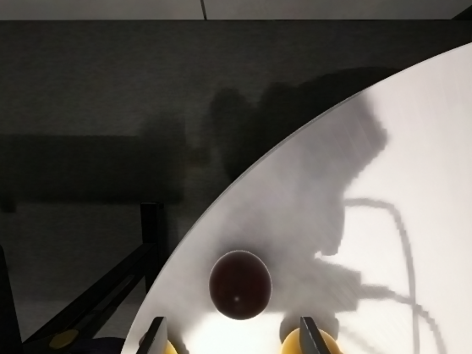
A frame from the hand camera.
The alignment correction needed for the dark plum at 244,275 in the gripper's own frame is 9 mm right and 24 mm up.
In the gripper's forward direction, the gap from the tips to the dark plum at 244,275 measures 10 mm.
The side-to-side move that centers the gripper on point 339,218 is 99 mm right.
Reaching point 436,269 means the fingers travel 197 mm right, 6 mm up and 51 mm forward.
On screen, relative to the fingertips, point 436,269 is higher.
